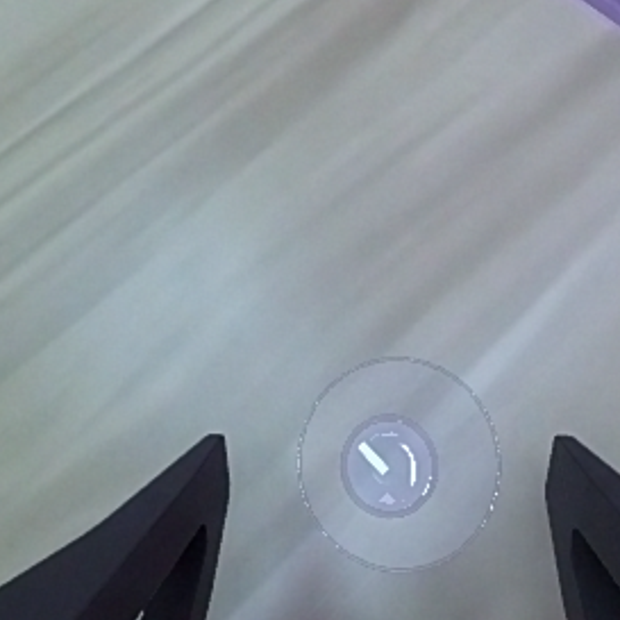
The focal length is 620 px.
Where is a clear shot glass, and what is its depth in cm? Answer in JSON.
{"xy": [425, 503], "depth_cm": 13.6}
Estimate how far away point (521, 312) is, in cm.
16.5
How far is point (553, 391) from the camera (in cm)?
15.7
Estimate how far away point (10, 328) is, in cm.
16.5
